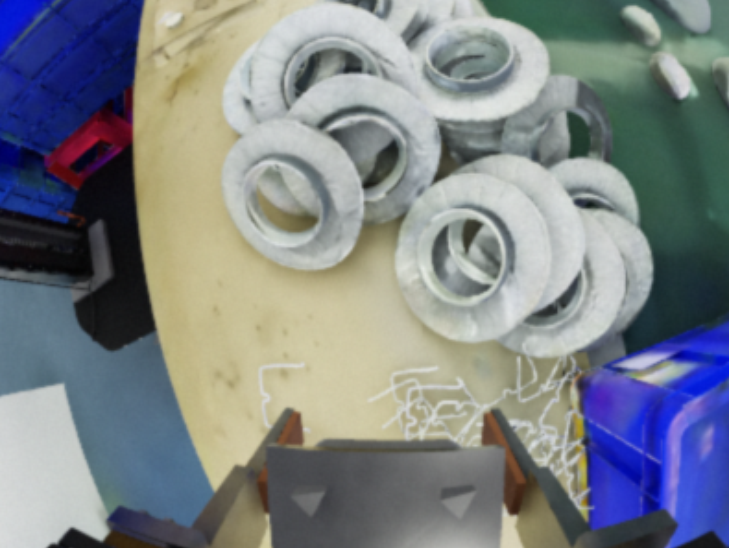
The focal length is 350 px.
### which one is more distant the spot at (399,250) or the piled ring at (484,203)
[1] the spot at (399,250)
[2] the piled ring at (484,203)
1

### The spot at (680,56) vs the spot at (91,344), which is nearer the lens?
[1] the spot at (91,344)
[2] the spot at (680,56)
2

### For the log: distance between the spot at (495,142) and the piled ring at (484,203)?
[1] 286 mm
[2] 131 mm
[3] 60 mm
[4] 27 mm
3

